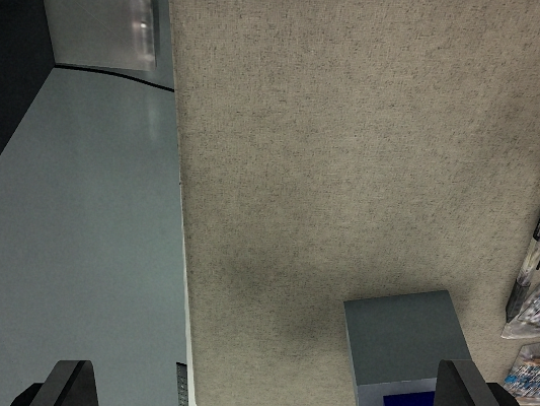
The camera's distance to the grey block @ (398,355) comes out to 39 cm.
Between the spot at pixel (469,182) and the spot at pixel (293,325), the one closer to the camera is the spot at pixel (469,182).
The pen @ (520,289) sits 41 cm from the camera.
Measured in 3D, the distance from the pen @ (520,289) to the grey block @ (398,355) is 12 cm.
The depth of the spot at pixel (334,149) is 32 cm.
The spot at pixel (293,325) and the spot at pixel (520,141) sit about 24 cm from each other.
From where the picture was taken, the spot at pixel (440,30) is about 27 cm away.
